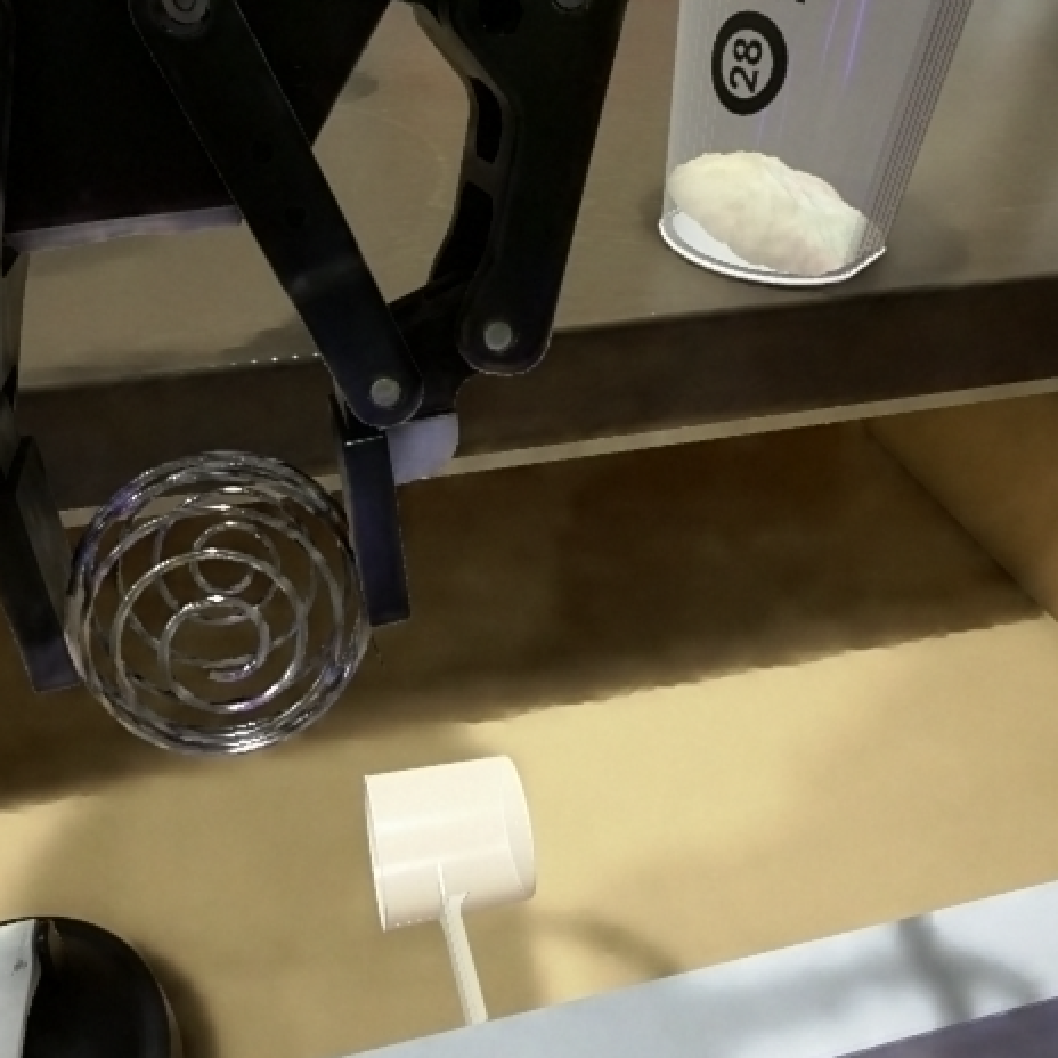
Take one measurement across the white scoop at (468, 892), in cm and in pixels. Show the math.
True size ≈ 4.8 cm
Endpoints: (378, 906), (535, 883)
Size in the image = √((535 − 378)² + (906 − 883)²) = 159 px
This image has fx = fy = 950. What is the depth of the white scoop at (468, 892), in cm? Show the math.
Distance = focal length × true size / size in the image = 950 × 4.8 / 159 = 28.7 cm
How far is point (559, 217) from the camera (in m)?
0.136
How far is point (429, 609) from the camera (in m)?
0.415
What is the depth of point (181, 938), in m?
0.301
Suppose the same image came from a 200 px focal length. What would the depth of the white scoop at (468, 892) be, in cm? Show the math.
Distance = focal length × true size / size in the image = 200 × 4.8 / 159 = 6.0 cm
